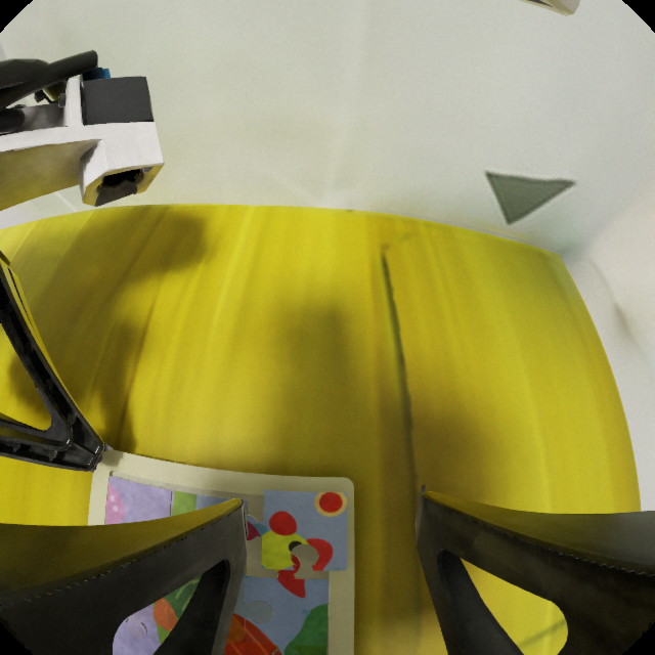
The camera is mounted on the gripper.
How far off is the white framed puzzle board located at (338, 606) from whoever took this picture? Use a full sentence.
Answer:
In camera coordinates, the white framed puzzle board located at (338, 606) has a depth of 75mm.
Tell me how far into the scene the spot at pixel (130, 513) sits, measured from the camera. Use a full sentence.
Answer:
The spot at pixel (130, 513) sits 84mm from the camera.
Estimate depth: the spot at pixel (210, 483). Use a full sentence.
Answer:
The estimated depth of the spot at pixel (210, 483) from the camera is 96mm.
Estimate depth: the spot at pixel (84, 181). Use a full sentence.
Answer:
Along the camera's viewing axis, the spot at pixel (84, 181) is 72mm out.
I need to know: is the spot at pixel (316, 602) over 200mm from the camera? Yes or no?
Answer:
No.
Say the depth of the spot at pixel (80, 434). Use a full sentence.
Answer:
The camera depth at the spot at pixel (80, 434) is 77mm.
